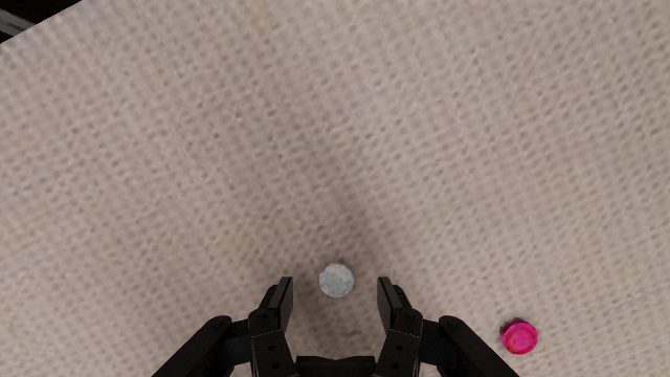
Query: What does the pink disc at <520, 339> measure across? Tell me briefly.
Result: About 2.9cm across.
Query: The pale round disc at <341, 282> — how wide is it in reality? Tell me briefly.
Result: It's about 2.7cm across.
